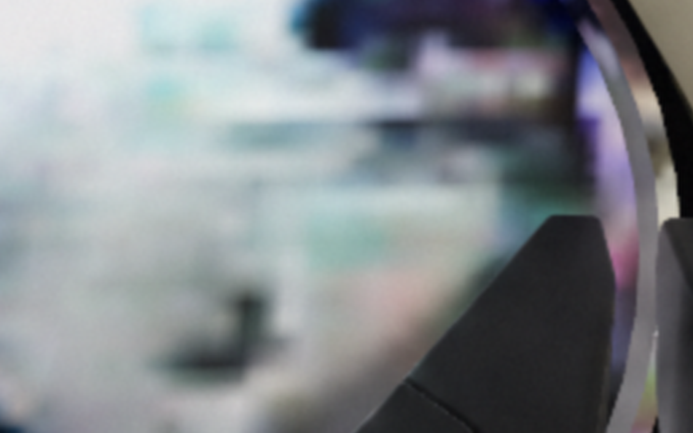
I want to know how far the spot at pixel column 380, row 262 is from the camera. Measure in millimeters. about 115 mm
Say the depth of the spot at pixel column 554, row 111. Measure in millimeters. about 115 mm
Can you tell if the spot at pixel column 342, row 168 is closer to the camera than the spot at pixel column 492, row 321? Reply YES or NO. NO
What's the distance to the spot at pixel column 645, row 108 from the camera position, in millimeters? about 107 mm
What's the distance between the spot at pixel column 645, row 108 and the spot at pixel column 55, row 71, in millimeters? about 48 mm
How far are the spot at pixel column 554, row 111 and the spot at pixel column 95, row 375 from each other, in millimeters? about 42 mm
